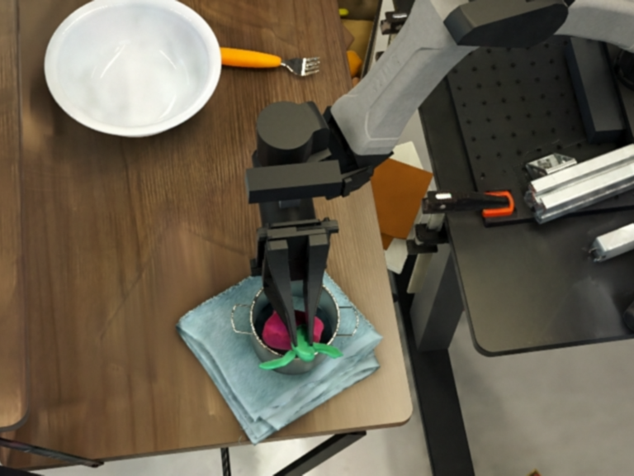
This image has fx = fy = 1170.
In camera coordinates, the plush toy seen at 279,340 has a depth of 1.21 m.
The distance between the camera and the white charger seen at 603,250 comes out to 1.34 m.
The estimated depth of the orange handled fork seen at 226,53 from the camera is 1.49 m.
From the plush toy seen at 279,340 to the white bowl seen at 99,81 it is 0.46 m.
The white bowl seen at 99,81 has a depth from the camera of 1.47 m.
Straight-line distance, pixel 511,148 to the white charger seen at 603,250: 0.17 m.
